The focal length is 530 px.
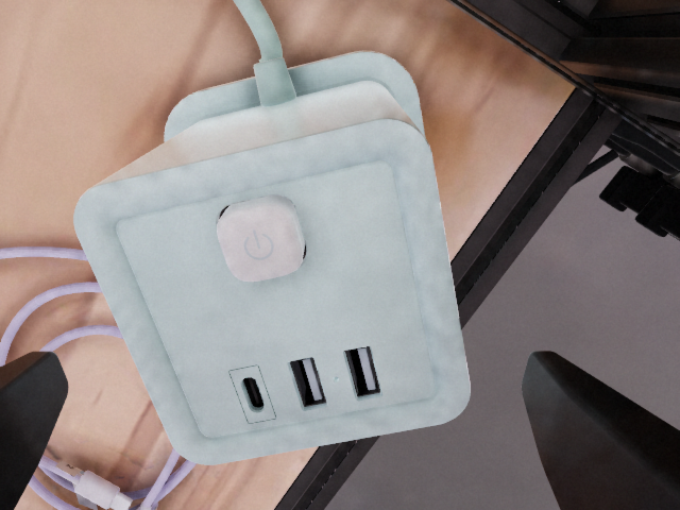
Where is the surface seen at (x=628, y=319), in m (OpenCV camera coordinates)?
(0.634, 0.141, 1.161)

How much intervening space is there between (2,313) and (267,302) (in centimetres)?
15.5

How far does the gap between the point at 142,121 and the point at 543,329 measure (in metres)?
1.143

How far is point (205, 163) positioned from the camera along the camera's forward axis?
0.298 ft

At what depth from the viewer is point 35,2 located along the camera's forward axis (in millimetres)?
162

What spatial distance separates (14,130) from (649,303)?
1253mm

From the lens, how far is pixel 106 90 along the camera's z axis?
0.172m

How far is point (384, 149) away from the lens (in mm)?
90

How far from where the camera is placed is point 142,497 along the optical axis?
234mm

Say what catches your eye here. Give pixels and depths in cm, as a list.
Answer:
- light green power strip [259,330]: 10.5 cm
- purple coiled cable [99,489]: 22.0 cm

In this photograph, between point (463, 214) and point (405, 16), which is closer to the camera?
point (405, 16)

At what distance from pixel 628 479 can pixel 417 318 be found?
0.045m

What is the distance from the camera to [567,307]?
1.151m

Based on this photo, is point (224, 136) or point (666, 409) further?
point (666, 409)

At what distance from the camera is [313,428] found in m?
0.113

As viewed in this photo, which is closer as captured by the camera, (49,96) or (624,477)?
(624,477)

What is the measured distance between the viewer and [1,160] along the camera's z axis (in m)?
0.181

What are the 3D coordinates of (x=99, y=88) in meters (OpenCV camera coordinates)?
(-0.078, -0.054, 0.172)
